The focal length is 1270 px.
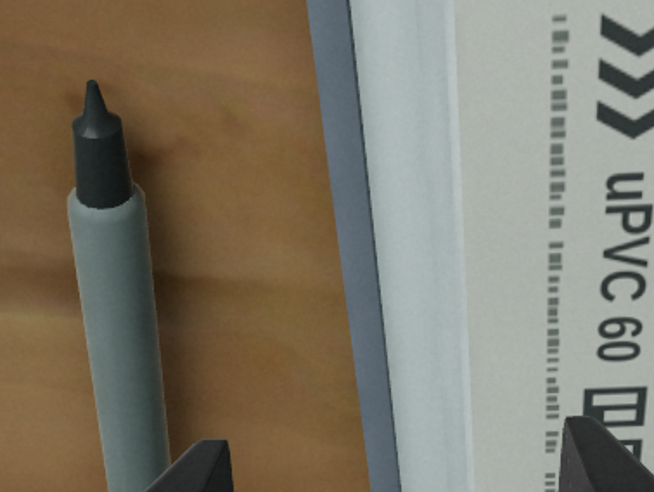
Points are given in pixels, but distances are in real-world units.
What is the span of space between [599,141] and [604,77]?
10 mm

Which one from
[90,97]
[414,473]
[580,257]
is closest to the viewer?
[580,257]

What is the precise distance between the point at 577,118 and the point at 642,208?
1.9 cm

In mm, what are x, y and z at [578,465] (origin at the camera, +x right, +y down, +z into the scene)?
(22, 19, 110)

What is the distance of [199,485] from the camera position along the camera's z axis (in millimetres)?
111

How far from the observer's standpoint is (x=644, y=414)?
20.5 cm

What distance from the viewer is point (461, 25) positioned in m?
0.16

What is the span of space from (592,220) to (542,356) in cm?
2.8

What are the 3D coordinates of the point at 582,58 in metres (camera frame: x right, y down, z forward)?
(0.032, -0.024, 0.161)

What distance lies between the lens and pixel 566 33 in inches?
6.24

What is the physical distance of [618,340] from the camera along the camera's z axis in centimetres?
19.4

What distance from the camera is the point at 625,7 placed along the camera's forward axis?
0.15 metres

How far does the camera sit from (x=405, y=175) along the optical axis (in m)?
0.21

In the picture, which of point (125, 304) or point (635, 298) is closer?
point (635, 298)

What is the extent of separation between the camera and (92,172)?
0.692ft

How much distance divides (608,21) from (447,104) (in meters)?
0.04

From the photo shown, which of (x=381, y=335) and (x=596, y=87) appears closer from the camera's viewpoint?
(x=596, y=87)

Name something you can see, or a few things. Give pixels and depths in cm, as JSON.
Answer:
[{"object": "grey pen", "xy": [115, 309], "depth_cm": 22.8}]
